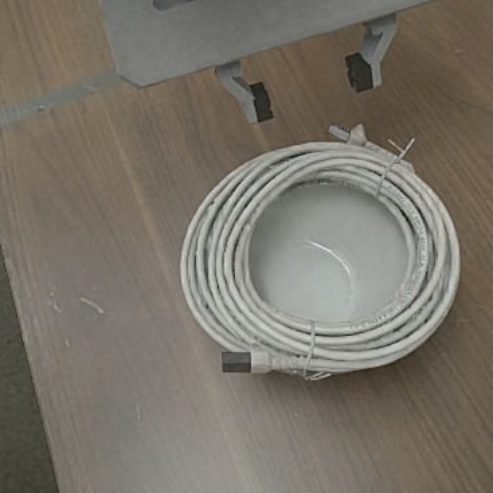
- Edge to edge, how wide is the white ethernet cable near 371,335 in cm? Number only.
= 16.0
